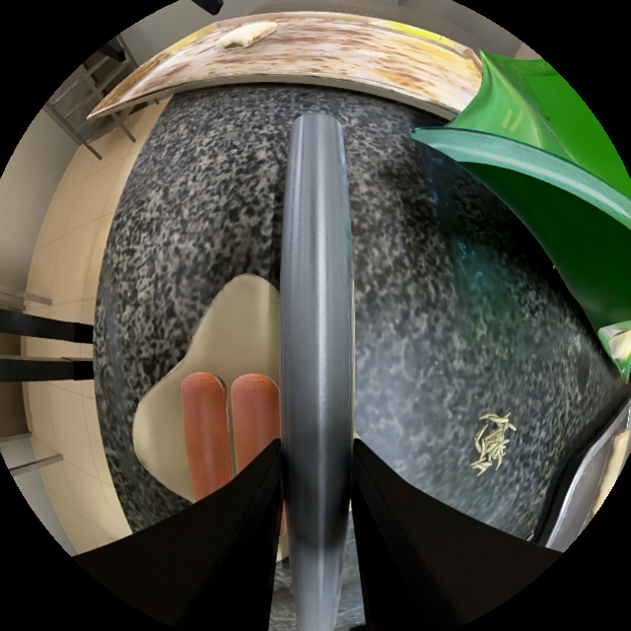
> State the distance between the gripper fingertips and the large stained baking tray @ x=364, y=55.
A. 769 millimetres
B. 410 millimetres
B. 410 millimetres
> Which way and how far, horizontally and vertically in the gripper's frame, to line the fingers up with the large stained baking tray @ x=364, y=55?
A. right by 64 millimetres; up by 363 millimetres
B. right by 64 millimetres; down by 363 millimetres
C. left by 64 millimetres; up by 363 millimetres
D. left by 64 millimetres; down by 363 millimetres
A. right by 64 millimetres; up by 363 millimetres
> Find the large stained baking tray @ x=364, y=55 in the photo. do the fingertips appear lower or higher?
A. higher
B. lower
B. lower
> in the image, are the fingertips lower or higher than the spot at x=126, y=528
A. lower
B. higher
B. higher
